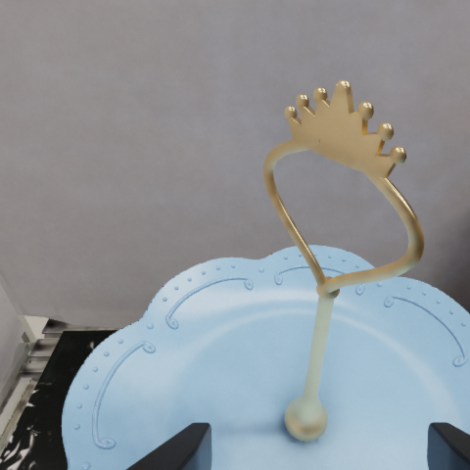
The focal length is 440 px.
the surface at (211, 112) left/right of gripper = Left
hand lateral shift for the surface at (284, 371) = Left: 9 mm
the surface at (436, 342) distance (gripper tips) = 94 mm
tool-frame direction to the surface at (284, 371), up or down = Down
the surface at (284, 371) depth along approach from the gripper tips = 68 mm
